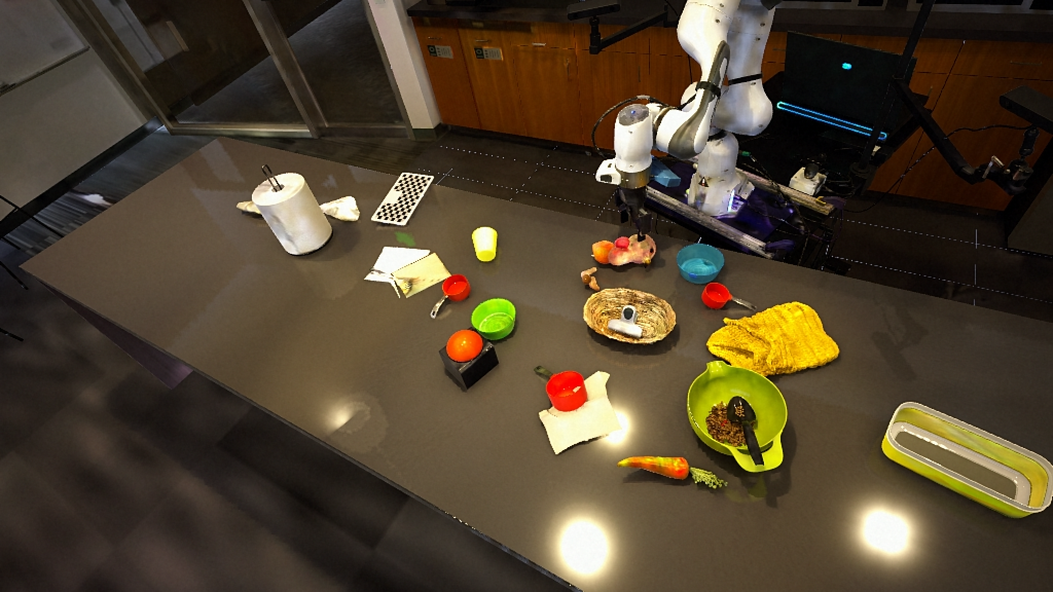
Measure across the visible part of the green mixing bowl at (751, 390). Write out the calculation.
Physical size ~ 19.5 cm
Opposite edges: (693, 383), (780, 439)
Apparent size = sqrt((780 - 693)**2 + (439 - 383)**2) = 103 px
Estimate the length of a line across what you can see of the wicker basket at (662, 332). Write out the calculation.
Physical size ~ 22.5 cm
Opposite edges: (584, 307), (674, 325)
Apparent size = sqrt((674 - 584)**2 + (325 - 307)**2) = 92 px
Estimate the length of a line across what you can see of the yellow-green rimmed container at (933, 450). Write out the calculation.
Physical size ~ 12.4 cm
Opposite edges: (957, 492), (984, 430)
Apparent size = sqrt((984 - 957)**2 + (492 - 430)**2) = 68 px
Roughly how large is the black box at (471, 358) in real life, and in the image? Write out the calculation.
Physical size ~ 13.4 cm
Opposite edges: (450, 337), (486, 374)
Apparent size = sqrt((486 - 450)**2 + (374 - 337)**2) = 52 px
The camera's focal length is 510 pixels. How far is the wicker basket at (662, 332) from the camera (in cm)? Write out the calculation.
Distance = focal length * physical size / apparent size = 510 * 22.5 / 92 = 124.7 cm
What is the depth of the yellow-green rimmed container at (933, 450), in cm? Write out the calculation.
Distance = focal length * physical size / apparent size = 510 * 12.4 / 68 = 93.0 cm
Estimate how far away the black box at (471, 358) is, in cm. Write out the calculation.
Distance = focal length * physical size / apparent size = 510 * 13.4 / 52 = 131.4 cm
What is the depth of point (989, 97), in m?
2.19
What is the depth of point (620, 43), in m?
2.82
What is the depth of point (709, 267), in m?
1.40
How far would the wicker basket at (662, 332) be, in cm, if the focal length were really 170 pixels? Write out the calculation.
Distance = focal length * physical size / apparent size = 170 * 22.5 / 92 = 41.6 cm
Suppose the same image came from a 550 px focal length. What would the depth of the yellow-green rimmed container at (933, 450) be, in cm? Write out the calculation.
Distance = focal length * physical size / apparent size = 550 * 12.4 / 68 = 100.3 cm
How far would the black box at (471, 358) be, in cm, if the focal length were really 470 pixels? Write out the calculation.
Distance = focal length * physical size / apparent size = 470 * 13.4 / 52 = 121.1 cm
